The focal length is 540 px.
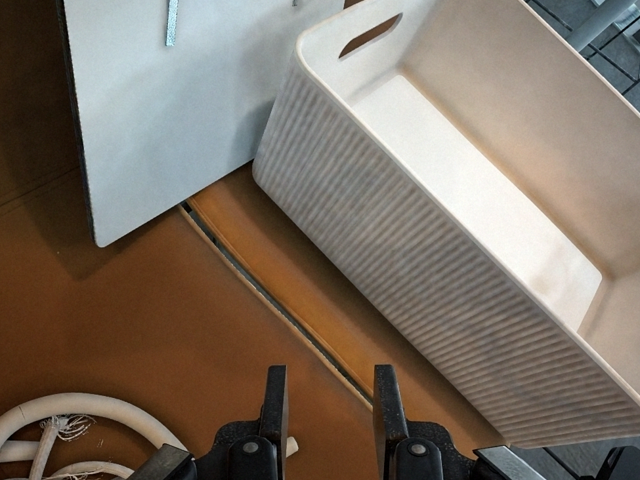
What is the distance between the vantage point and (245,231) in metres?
0.47

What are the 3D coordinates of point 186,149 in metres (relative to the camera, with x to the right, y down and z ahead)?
(-0.102, -0.069, 0.409)

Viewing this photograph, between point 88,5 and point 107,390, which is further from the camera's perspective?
point 107,390

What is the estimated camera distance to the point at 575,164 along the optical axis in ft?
1.94

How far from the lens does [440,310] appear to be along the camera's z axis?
0.43m

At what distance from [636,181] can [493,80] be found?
18.2cm

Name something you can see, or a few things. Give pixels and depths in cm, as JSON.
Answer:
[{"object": "white basket", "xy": [527, 301], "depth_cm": 36.9}, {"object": "white rope", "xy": [88, 401], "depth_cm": 36.4}]

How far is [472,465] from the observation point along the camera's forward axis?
0.445 feet

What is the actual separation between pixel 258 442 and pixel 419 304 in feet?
1.05

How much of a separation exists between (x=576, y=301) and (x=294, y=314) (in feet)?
1.10

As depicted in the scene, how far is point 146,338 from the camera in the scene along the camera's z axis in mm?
412

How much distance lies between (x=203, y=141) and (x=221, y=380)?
187mm

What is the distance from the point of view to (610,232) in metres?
0.61

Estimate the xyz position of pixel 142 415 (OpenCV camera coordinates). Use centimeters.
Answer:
(-12.4, 12.3, 37.6)

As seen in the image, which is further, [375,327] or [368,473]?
[375,327]

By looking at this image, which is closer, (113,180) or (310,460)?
(113,180)

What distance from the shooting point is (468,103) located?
628mm

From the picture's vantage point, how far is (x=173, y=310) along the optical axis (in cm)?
42.4
